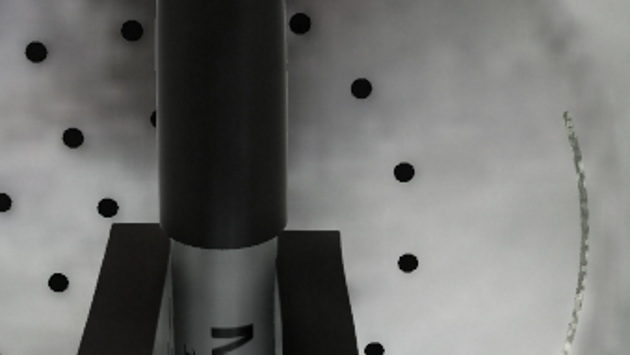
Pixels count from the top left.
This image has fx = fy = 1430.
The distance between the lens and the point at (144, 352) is 12.5 cm.
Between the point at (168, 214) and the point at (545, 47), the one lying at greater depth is the point at (545, 47).
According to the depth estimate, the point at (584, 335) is 18.7 cm from the camera.
